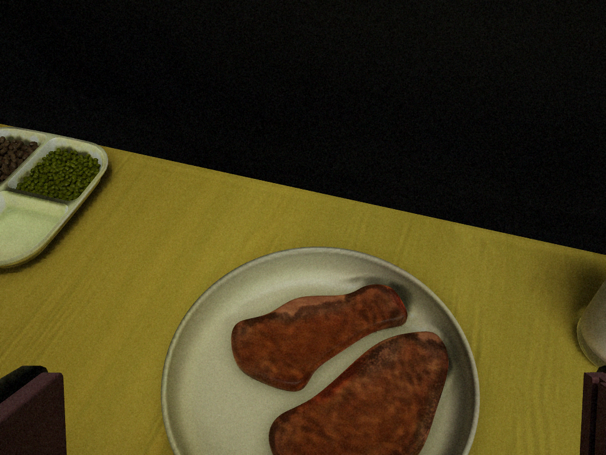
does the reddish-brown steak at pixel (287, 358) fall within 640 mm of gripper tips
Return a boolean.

true

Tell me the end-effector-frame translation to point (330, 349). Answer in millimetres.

right: 16, down: 81, forward: 267

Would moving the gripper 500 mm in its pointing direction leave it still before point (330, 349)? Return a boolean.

false

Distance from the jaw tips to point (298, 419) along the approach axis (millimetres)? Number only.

231

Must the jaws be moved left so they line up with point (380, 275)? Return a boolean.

false

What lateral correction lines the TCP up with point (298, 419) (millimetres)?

left: 6

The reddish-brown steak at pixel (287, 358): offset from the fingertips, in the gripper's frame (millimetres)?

left: 14, down: 85, forward: 262

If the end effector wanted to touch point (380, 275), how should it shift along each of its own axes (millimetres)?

right: 57, down: 36, forward: 310

